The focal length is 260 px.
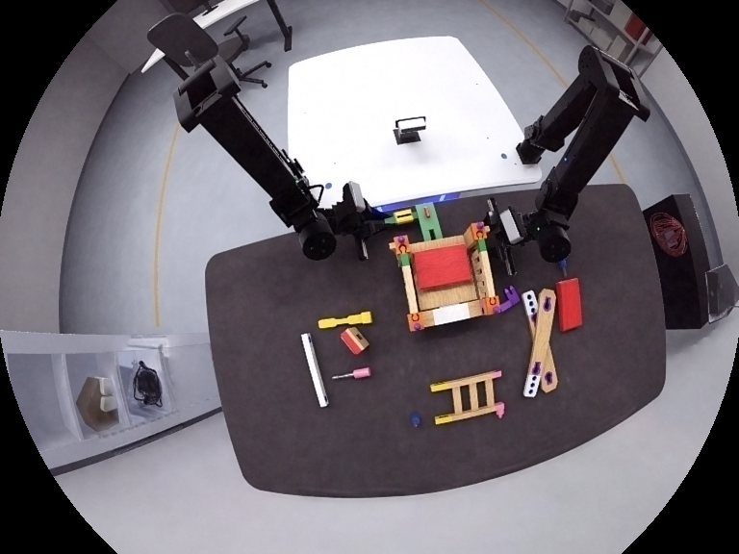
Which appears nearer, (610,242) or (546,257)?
(546,257)

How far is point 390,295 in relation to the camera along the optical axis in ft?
1.856

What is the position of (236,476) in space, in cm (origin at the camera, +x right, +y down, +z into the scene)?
(-45.0, 67.4, 60.4)

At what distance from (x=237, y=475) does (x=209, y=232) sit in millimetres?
1519

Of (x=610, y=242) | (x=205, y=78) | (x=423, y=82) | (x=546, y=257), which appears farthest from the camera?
(x=423, y=82)

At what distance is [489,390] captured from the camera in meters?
0.491

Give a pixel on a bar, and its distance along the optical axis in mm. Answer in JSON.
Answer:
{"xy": [319, 388], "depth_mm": 536}

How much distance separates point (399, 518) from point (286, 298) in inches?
23.68

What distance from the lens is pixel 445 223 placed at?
571 millimetres

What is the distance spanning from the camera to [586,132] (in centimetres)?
24.1

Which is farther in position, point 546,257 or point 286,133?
point 286,133

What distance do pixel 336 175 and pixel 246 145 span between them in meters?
0.338

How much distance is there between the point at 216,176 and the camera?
1622 mm

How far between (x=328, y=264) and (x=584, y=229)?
685mm

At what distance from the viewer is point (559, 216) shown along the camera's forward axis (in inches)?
15.14

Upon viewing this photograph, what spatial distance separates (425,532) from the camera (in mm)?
340

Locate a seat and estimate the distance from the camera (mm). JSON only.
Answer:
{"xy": [446, 259], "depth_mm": 480}

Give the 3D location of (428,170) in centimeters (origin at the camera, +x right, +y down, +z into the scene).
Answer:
(14.5, -26.0, 58.3)

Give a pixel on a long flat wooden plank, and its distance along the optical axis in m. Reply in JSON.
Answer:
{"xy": [541, 347], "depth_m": 0.480}

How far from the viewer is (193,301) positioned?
1.489 m
